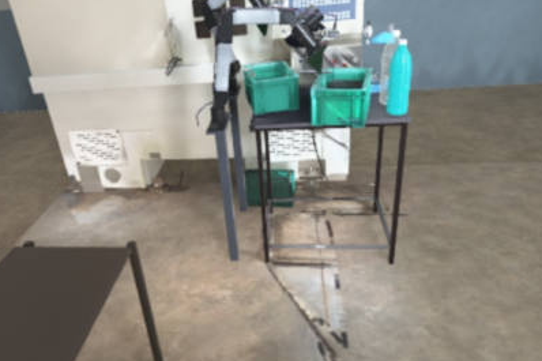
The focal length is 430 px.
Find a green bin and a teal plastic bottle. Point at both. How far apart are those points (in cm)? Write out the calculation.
Green bin: at (328, 104), depth ≈ 167.5 cm
Teal plastic bottle: at (399, 105), depth ≈ 170.1 cm
Gap across the image ≈ 28.8 cm
Depth gap = 170.1 − 167.5 = 2.6 cm
Total distance = √(gap across the image² + depth gap²) = √(28.8² + 2.6²) = 28.9 cm
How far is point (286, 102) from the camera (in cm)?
190.4
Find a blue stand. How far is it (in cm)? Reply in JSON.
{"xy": [386, 37], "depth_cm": 192.6}
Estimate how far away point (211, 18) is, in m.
2.085
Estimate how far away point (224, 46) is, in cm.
168.9
